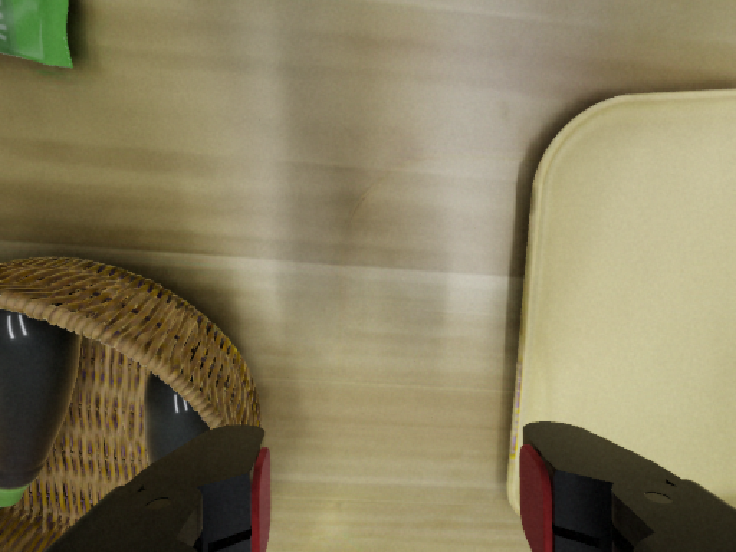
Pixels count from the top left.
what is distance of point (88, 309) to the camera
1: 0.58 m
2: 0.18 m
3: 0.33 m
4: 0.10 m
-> 2: 0.18 m
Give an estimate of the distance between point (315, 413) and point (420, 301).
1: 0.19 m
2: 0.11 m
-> 2: 0.11 m
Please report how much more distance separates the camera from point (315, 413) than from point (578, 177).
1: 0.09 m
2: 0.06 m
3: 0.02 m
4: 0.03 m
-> 2: 0.06 m
